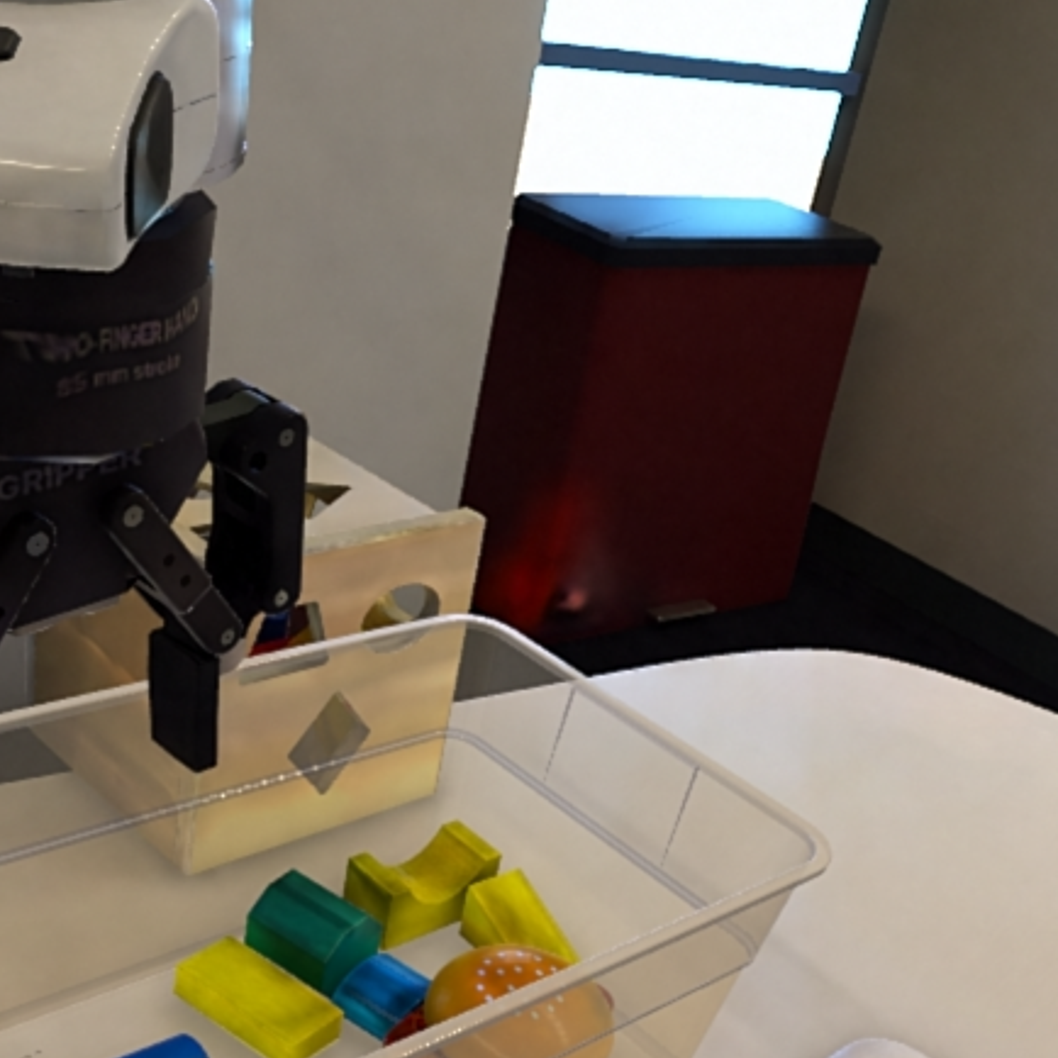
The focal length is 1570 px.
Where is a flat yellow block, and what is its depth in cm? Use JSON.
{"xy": [237, 993], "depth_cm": 57.5}
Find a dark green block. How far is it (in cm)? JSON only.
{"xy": [298, 915], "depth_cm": 59.3}
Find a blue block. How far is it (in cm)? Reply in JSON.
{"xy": [383, 1000], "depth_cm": 58.7}
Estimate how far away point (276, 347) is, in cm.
189.2
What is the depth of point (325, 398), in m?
1.972
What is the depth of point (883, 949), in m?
0.698
